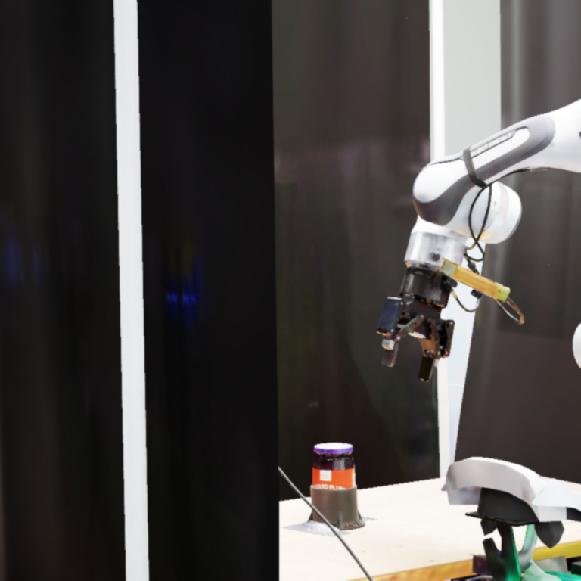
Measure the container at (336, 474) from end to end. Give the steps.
Actual size ≈ 7.2 cm
Endpoints: (312, 471), (354, 471)
Size in pixels = 354 − 312 = 42 px
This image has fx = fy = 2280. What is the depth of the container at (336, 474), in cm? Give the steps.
Distance = focal length × actual size / size in pixels = 2280 × 7.2 / 42 = 390.9 cm
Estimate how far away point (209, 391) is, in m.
3.024
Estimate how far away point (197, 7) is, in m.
2.983
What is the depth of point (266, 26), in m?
2.911
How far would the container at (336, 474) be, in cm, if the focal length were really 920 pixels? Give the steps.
Distance = focal length × actual size / size in pixels = 920 × 7.2 / 42 = 157.7 cm
